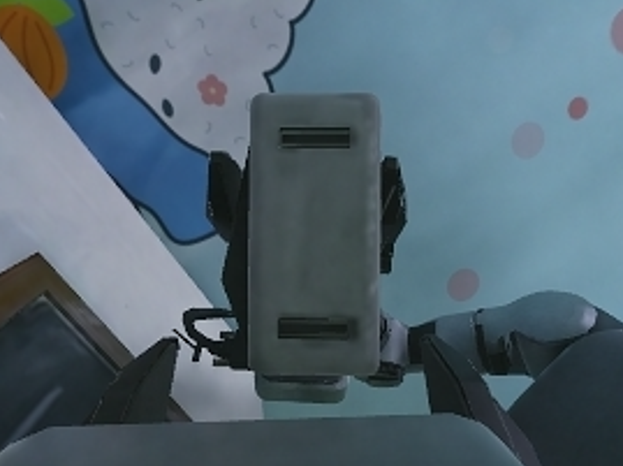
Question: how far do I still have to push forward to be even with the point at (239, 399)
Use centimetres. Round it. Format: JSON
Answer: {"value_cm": 18}

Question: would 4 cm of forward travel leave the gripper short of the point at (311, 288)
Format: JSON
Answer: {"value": false}

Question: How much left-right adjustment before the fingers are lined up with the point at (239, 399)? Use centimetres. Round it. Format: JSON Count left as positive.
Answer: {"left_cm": 8}

